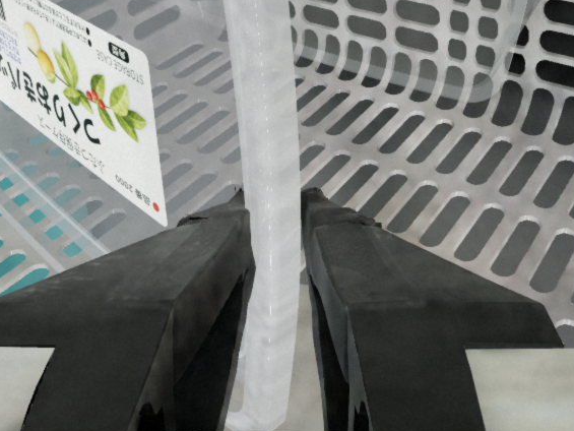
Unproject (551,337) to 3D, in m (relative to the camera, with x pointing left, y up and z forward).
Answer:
(-0.031, -0.014, 0.089)

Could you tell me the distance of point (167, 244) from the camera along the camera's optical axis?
4.88 inches

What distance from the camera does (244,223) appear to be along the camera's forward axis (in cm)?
14.2

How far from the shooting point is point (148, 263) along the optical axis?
11.2 cm

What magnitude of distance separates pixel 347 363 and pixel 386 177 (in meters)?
0.24

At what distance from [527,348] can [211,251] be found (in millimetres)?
51

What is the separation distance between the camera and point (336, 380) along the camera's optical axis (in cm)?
13.1

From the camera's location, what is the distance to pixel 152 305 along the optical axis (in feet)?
0.31

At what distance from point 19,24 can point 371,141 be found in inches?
6.98

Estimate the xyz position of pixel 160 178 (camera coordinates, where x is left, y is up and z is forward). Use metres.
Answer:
(0.033, 0.010, 0.191)

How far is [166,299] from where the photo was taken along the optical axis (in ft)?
0.31

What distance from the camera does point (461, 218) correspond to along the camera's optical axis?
30.1 centimetres

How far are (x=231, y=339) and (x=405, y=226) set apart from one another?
31.9cm

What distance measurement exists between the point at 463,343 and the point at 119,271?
5.0cm

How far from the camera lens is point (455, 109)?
353 millimetres

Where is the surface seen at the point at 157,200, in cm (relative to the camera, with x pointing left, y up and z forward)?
(3.5, 0.4, 19.8)

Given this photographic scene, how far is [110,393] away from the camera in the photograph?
83 mm
